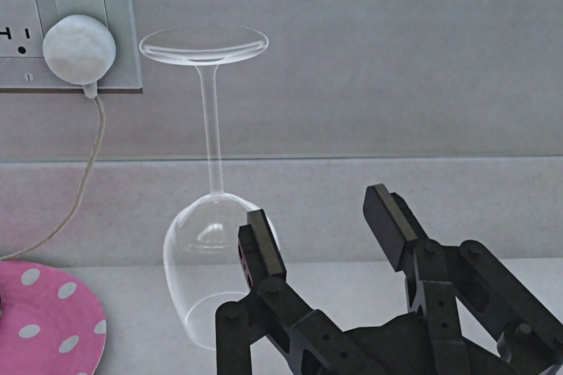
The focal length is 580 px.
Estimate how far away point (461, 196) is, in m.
0.488
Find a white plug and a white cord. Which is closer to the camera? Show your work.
White plug: pixel (64, 52), depth ≈ 38.7 cm
White cord: pixel (95, 149), depth ≈ 43.8 cm
Compare the depths: 38.7 < 43.8
Closer to the camera: white plug
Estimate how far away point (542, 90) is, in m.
0.454
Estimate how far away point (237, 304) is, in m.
0.218
